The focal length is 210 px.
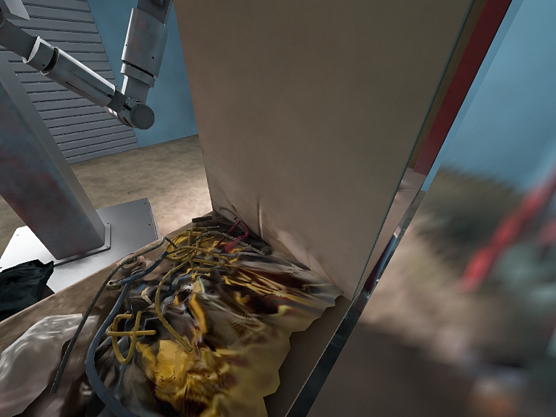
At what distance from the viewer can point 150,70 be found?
24.90 inches

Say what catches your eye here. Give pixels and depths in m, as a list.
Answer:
- blue-grey cable (90, 357): 0.208 m

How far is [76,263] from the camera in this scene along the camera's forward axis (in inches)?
31.09

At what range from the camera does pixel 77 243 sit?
0.790m

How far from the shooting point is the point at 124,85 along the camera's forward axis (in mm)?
634

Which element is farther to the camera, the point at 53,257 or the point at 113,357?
the point at 53,257

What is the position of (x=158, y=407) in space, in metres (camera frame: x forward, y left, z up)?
(0.184, 0.103, -0.173)

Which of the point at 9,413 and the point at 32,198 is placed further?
the point at 32,198

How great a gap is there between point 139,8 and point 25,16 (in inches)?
11.19

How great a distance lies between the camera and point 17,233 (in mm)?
911

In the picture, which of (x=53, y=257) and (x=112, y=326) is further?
(x=53, y=257)

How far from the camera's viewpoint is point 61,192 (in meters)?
0.689

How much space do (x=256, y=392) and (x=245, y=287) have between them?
0.361 ft

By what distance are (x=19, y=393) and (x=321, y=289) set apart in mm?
317

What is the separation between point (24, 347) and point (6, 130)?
2.188ft

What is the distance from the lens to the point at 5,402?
0.191 meters

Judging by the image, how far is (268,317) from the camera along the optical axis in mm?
244

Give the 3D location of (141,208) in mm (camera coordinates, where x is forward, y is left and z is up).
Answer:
(1082, 695, 2)
